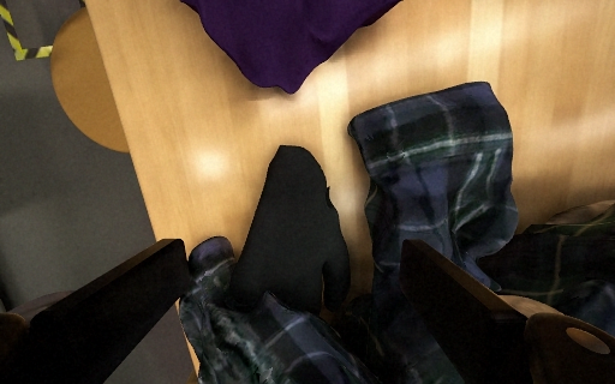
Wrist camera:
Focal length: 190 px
farther item, the spot at (198, 101) vs the spot at (99, 160): spot at (99, 160)
depth of the spot at (60, 42) (cm): 44.3
the spot at (42, 3) depth (cm): 101.7
farther one between the spot at (105, 267) and the spot at (475, 136): spot at (105, 267)
estimated 3D distance, the spot at (105, 267) to the spot at (60, 42) (cm): 144.6
est. distance the spot at (458, 239) to the spot at (99, 160) (cm): 172.8
distance from camera to the spot at (458, 239) (cm): 14.5
